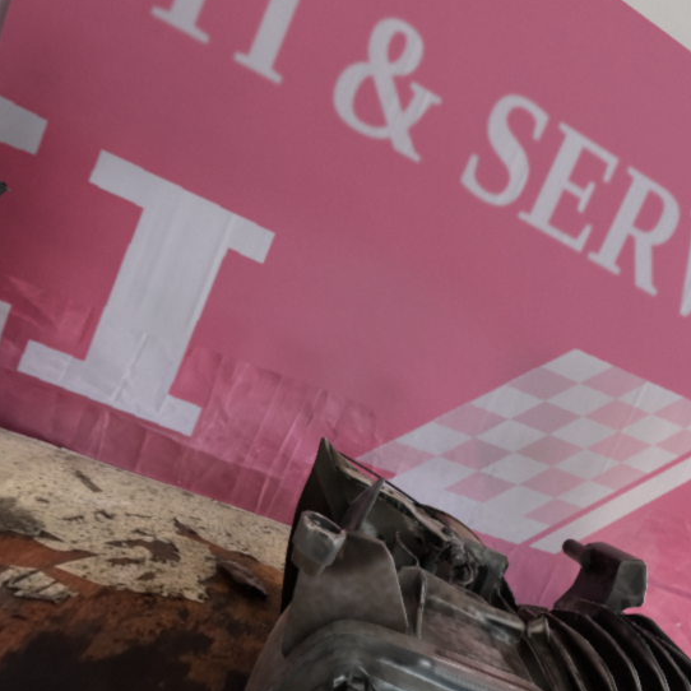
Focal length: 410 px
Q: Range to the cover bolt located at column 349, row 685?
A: Approx. 5.1 in.
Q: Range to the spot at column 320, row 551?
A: Approx. 6.4 in.
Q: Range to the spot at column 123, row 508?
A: Approx. 18.4 in.
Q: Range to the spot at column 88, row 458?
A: Approx. 21.8 in.
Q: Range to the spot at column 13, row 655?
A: Approx. 9.9 in.
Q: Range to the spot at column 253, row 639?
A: Approx. 13.3 in.
